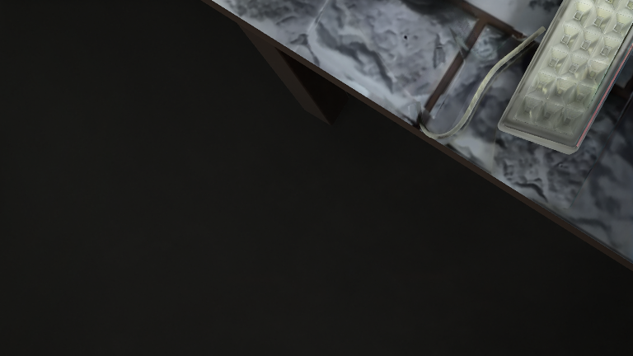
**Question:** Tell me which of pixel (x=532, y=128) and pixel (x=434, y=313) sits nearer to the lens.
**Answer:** That would be pixel (x=532, y=128).

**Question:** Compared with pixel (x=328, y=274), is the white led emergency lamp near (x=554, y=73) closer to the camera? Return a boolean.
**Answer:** true

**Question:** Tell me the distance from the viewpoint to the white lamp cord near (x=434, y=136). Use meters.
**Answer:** The white lamp cord near (x=434, y=136) sits about 0.68 m away.

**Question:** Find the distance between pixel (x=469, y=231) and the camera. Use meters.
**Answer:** Its depth is about 1.42 m.

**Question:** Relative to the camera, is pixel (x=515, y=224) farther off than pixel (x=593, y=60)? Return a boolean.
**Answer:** true

